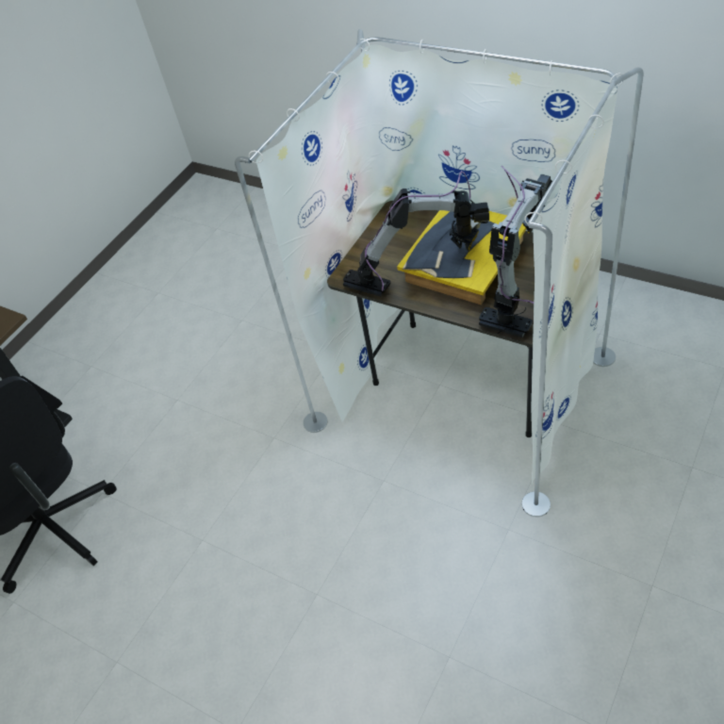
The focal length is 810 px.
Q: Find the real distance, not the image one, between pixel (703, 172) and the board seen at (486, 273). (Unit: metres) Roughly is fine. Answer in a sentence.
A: As the crow flies, pixel (703, 172) to the board seen at (486, 273) is 1.2m.
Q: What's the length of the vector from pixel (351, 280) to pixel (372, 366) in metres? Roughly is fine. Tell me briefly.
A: distance from pixel (351, 280) to pixel (372, 366) is roughly 0.6m
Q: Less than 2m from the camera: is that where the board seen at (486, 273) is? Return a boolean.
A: False
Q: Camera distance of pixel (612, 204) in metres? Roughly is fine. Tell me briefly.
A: From the lens, pixel (612, 204) is about 4.0m away.
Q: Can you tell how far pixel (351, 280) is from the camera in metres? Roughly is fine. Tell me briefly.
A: Along the camera's viewing axis, pixel (351, 280) is 3.4m out.
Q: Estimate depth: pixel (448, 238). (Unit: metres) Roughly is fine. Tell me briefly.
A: Pixel (448, 238) has a depth from the camera of 3.4m.
